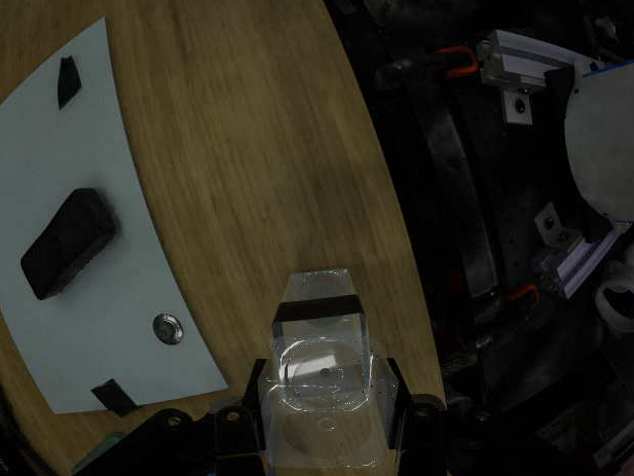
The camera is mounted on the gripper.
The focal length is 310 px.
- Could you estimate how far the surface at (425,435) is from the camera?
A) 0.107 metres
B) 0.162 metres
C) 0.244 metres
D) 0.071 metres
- D
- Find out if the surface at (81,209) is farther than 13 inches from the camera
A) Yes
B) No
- B
